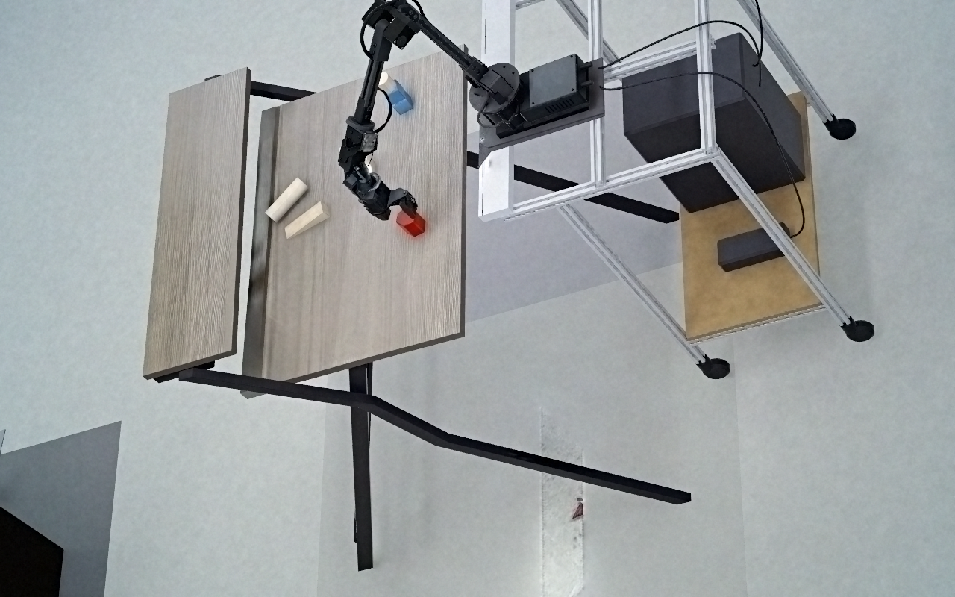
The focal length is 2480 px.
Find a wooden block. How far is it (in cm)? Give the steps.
Pixel: (302, 225)
Edges: (285, 231), (328, 207)
Size in pixels = √((328 − 285)² + (231 − 207)²) = 49 px
True size ≈ 9.6 cm
Depth = focal length × true size ÷ size in pixels = 2480 × 9.6 ÷ 49 = 485.9 cm
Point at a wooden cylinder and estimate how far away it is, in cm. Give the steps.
Pixel: (292, 189)
Edges: (270, 217), (303, 182)
Size in pixels = √((303 − 270)² + (217 − 182)²) = 48 px
True size ≈ 9.1 cm
Depth = focal length × true size ÷ size in pixels = 2480 × 9.1 ÷ 48 = 470.2 cm
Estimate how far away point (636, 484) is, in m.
4.728
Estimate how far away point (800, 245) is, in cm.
472.2
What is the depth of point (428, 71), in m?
4.647
